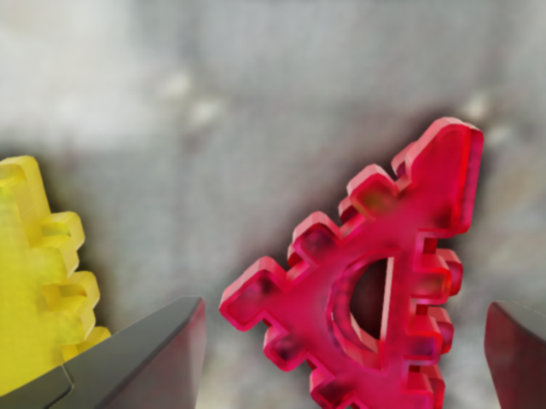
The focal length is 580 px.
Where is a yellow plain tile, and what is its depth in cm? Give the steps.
Position in the image: (26, 166)
Edges: (8, 157), (78, 248)
Apparent size = √((78 - 8)² + (248 - 157)²) = 115 px
Actual size ≈ 2.3 cm
Depth = focal length · actual size / apparent size = 580 · 2.3 / 115 = 11.6 cm
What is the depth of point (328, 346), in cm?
11.8
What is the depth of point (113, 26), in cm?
11.0
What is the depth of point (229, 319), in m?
0.12
